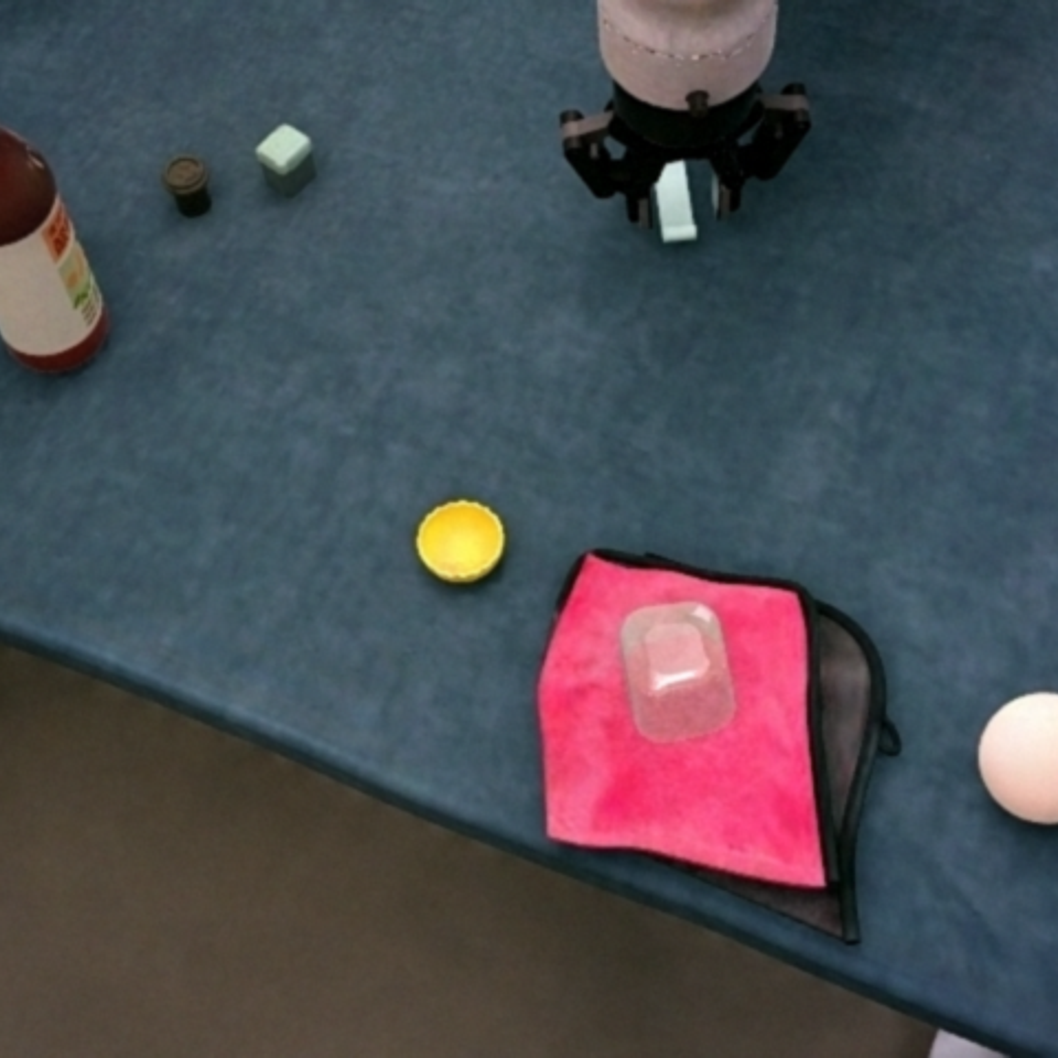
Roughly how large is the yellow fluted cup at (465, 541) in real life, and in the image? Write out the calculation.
True span ≈ 4.6 cm
Edge pixels: (417, 541), (501, 541)
Span in the image = 501 − 417 = 84 px
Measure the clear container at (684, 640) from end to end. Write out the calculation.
True span ≈ 6.8 cm
Edge pixels: (664, 604), (689, 738)
Span in the image = √((689 − 664)² + (738 − 604)²) = 136 px
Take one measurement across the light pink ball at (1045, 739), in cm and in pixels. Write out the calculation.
True span ≈ 6.1 cm
Edge pixels: (1045, 694), (1045, 822)
Span in the image = 822 − 694 = 128 px
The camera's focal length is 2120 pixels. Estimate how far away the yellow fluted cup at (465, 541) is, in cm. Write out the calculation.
Depth = focal length × true span ÷ span in the image = 2120 × 4.6 ÷ 84 = 116.1 cm
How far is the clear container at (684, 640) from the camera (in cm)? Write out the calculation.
Depth = focal length × true span ÷ span in the image = 2120 × 6.8 ÷ 136 = 106.0 cm
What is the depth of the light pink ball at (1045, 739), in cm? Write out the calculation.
Depth = focal length × true span ÷ span in the image = 2120 × 6.1 ÷ 128 = 101.0 cm
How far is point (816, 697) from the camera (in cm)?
107.2
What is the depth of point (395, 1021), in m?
1.80
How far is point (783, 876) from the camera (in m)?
1.02
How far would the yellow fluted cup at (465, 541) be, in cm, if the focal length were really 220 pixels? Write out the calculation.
Depth = focal length × true span ÷ span in the image = 220 × 4.6 ÷ 84 = 12.0 cm
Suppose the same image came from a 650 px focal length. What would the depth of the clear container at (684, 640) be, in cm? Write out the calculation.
Depth = focal length × true span ÷ span in the image = 650 × 6.8 ÷ 136 = 32.5 cm
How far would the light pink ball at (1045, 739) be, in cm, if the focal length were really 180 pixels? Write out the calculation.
Depth = focal length × true span ÷ span in the image = 180 × 6.1 ÷ 128 = 8.6 cm
